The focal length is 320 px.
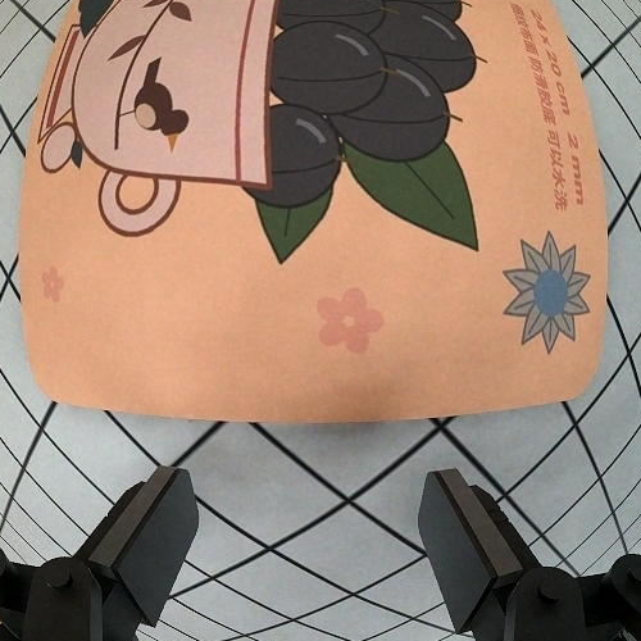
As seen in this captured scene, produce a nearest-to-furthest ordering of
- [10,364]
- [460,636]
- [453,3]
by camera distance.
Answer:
1. [453,3]
2. [10,364]
3. [460,636]

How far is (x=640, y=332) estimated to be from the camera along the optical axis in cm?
8.7

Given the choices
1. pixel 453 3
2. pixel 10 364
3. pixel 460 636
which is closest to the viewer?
pixel 453 3

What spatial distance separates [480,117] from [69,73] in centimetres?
14.0

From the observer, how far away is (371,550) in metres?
0.10

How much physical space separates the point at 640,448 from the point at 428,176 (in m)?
0.17

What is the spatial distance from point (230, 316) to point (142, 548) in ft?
0.19

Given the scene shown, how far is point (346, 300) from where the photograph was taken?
8.0 centimetres

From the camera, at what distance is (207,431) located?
8.9 centimetres

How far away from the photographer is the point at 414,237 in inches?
3.08

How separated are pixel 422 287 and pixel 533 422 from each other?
6.5cm

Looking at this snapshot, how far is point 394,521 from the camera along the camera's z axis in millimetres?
95

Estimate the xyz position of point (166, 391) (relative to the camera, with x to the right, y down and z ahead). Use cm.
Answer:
(-4.4, 2.0, 8.4)

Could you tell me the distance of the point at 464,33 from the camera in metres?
0.07

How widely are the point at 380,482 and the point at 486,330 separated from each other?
2.24 inches

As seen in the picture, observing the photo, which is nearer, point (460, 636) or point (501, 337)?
point (501, 337)

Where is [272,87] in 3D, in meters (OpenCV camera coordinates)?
(-0.013, -0.063, 0.071)

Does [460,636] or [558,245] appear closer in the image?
[558,245]

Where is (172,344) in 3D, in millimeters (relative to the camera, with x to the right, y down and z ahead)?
(-41, 6, 82)

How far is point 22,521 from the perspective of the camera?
3.96 inches

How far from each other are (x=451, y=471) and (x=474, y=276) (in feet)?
0.17

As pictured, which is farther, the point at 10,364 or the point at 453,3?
the point at 10,364

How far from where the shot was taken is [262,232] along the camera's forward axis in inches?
3.05
